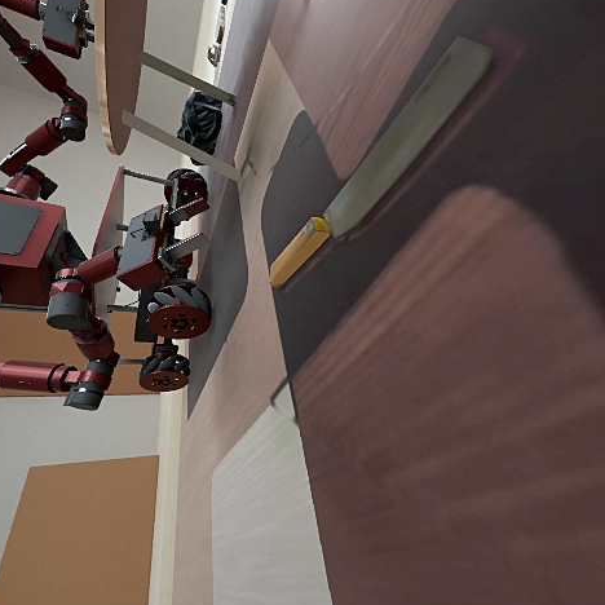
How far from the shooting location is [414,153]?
241 millimetres

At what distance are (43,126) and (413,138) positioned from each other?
1.292 meters

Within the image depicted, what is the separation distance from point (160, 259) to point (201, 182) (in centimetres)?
87.5

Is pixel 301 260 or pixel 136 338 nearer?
pixel 301 260

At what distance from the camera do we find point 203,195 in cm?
127.4

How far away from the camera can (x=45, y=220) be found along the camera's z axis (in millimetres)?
988

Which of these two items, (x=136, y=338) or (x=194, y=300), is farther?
(x=136, y=338)

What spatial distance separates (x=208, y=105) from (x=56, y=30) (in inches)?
21.03

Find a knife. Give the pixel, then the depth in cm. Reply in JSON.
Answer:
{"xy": [379, 175], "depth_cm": 27.8}

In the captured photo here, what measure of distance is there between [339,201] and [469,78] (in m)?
0.155

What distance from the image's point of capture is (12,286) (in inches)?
35.80

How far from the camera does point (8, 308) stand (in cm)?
111.8

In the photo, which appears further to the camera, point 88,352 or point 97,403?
point 97,403

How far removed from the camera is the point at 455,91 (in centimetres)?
21.2

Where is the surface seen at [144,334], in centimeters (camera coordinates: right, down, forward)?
(-54.0, 10.5, 104.4)

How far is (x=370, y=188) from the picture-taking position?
0.288m

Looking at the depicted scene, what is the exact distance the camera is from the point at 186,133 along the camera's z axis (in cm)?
124.9

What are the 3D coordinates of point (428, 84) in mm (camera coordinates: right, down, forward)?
(97, -168, 235)
